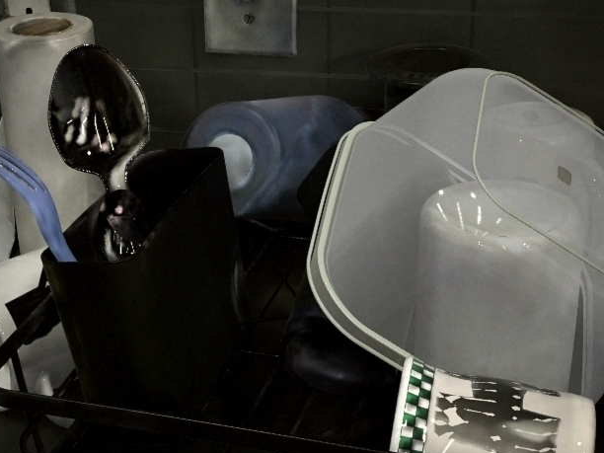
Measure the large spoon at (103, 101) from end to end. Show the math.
Actual size ≈ 6.6 cm
Edge pixels: (77, 170), (119, 60)
Size in the image = √((119 − 77)² + (170 − 60)²) = 118 px
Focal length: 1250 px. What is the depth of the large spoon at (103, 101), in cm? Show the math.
Depth = focal length × actual size ÷ size in the image = 1250 × 6.6 ÷ 118 = 69.9 cm
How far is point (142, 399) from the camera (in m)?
0.642
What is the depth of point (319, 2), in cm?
86.2
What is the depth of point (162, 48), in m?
0.907
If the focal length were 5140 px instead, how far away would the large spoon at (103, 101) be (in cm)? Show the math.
Depth = focal length × actual size ÷ size in the image = 5140 × 6.6 ÷ 118 = 287.5 cm
